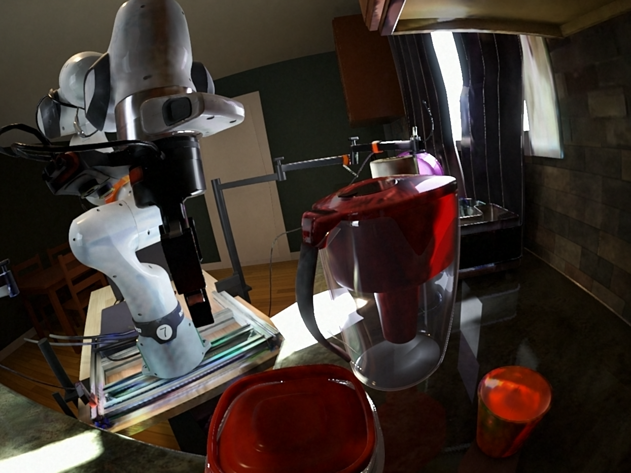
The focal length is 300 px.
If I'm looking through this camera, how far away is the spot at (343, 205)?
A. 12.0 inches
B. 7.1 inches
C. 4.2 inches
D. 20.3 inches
A
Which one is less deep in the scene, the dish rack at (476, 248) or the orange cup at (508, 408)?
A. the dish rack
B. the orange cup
B
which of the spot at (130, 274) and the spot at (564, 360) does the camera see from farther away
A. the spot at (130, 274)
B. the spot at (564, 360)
A
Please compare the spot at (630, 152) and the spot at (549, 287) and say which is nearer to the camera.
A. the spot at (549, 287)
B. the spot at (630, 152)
B
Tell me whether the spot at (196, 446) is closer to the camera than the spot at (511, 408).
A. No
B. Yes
A
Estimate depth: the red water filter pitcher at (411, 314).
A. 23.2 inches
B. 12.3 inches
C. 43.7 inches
B
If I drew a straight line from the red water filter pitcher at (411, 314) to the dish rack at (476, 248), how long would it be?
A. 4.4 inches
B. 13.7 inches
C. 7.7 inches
B
